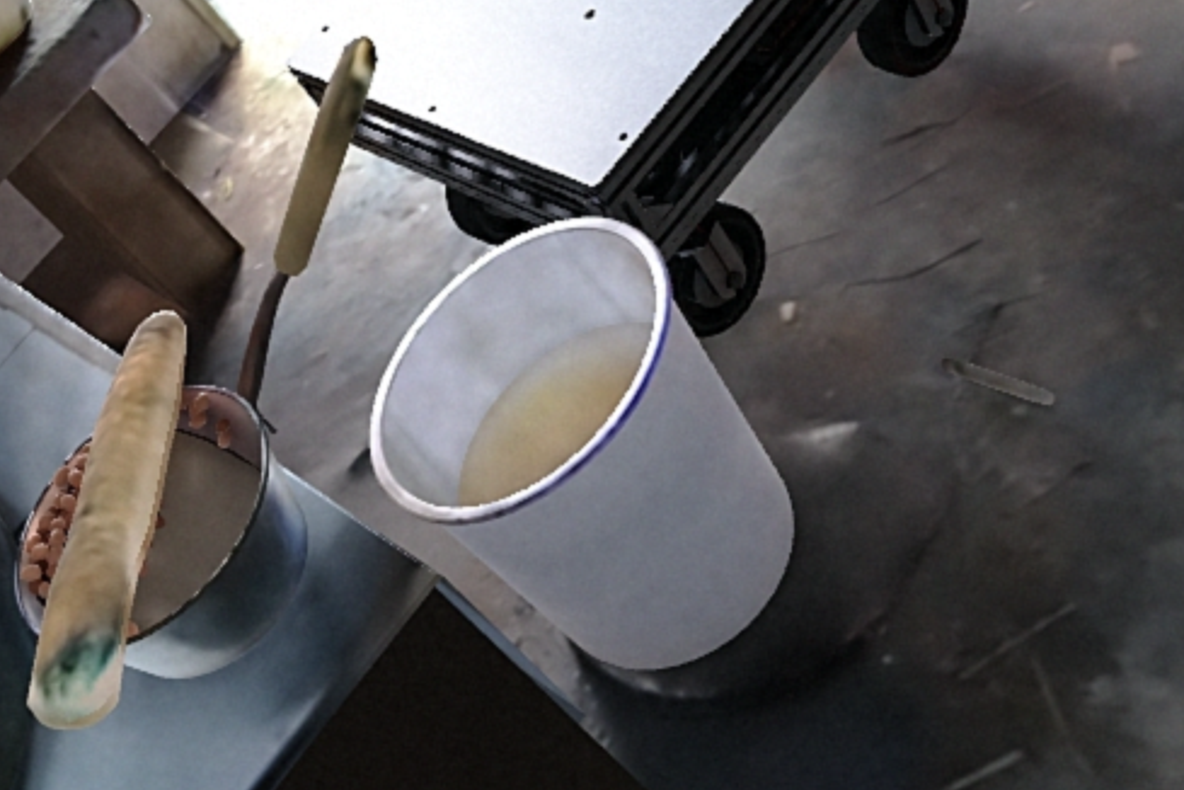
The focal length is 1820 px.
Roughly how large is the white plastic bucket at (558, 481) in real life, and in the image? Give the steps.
Physical size ~ 42.9 cm
Opposite edges: (466, 269), (678, 663)
Size in pixels = sqrt((678 - 466)**2 + (663 - 269)**2) = 447 px
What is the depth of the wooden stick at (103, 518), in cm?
98.9
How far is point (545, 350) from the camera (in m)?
1.82
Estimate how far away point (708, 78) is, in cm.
174.0
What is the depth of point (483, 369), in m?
1.80
